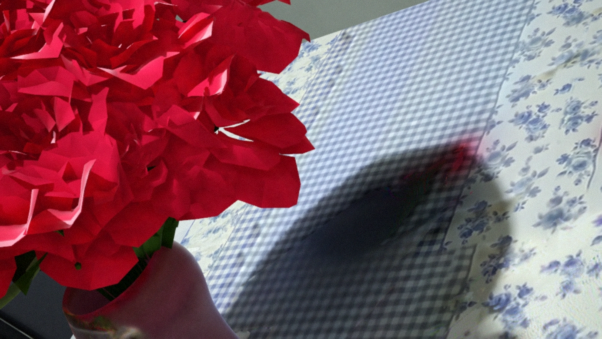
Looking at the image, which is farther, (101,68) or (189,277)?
(189,277)

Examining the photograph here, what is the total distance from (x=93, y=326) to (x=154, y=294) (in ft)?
0.17

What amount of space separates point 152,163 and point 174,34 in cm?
9.8

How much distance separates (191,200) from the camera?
0.58m

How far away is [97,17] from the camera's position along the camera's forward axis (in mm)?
621

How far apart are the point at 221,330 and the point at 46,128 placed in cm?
24.3

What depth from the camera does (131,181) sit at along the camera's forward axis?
21.69 inches

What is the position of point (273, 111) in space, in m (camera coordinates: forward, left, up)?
(0.622, 0.018, 0.039)

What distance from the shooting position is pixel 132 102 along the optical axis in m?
0.57

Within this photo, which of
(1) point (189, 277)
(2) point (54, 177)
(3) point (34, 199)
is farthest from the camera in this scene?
(1) point (189, 277)

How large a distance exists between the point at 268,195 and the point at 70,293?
215mm

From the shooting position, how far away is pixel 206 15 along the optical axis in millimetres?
615

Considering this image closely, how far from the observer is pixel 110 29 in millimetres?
624

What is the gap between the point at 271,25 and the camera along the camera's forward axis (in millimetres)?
717

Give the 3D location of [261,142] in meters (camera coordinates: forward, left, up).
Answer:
(0.618, 0.026, 0.018)

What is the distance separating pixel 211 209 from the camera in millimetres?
591

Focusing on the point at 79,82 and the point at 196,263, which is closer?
the point at 79,82

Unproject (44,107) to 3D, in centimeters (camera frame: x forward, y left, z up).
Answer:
(56.4, 15.5, 3.7)

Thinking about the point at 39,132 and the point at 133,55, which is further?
the point at 133,55

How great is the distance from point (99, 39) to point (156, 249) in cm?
17.2

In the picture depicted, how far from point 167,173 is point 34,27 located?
0.445 ft

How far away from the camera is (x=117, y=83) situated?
58.6 cm

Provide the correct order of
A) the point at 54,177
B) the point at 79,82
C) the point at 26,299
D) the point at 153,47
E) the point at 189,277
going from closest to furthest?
the point at 54,177 < the point at 79,82 < the point at 153,47 < the point at 189,277 < the point at 26,299
